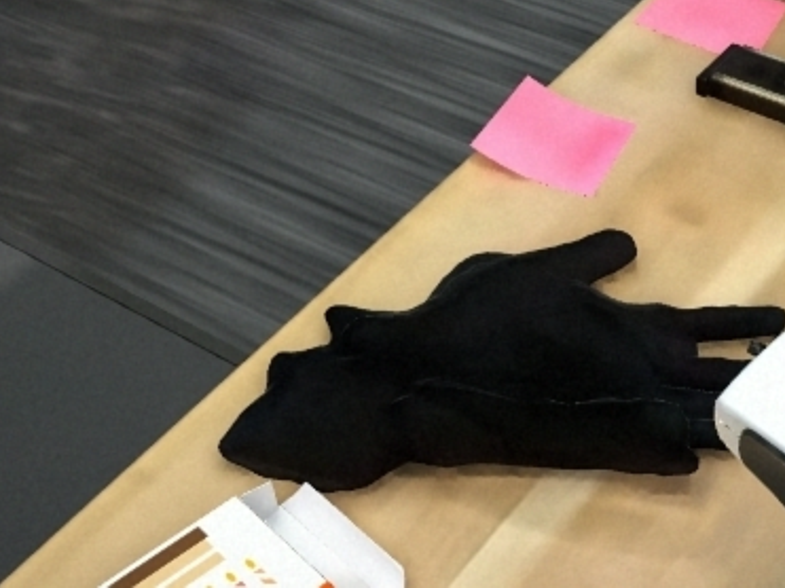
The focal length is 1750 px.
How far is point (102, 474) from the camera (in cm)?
222.3
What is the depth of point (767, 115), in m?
1.04
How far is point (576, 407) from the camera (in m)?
0.82
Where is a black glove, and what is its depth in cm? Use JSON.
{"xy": [384, 409], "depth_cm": 84.1}
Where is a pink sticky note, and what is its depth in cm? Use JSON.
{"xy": [582, 138], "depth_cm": 103.6}
